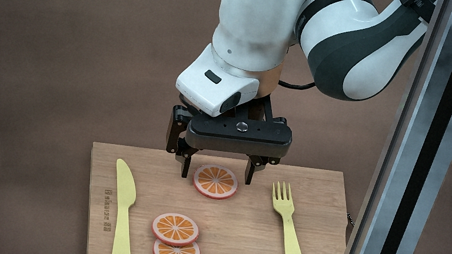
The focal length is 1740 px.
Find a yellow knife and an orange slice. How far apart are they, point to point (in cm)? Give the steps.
Yellow knife: at (120, 236), depth ≈ 210.1 cm
Orange slice: at (213, 177), depth ≈ 220.0 cm
Gap across the image ≈ 13.1 cm
Depth gap = 220.0 - 210.1 = 9.9 cm
Straight-line distance = sqrt(gap across the image^2 + depth gap^2) = sqrt(13.1^2 + 9.9^2) = 16.4 cm
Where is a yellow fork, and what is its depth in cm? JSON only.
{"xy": [293, 245], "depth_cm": 214.3}
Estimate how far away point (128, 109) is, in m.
2.289
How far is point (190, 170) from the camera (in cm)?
220.7
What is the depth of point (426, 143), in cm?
121.1
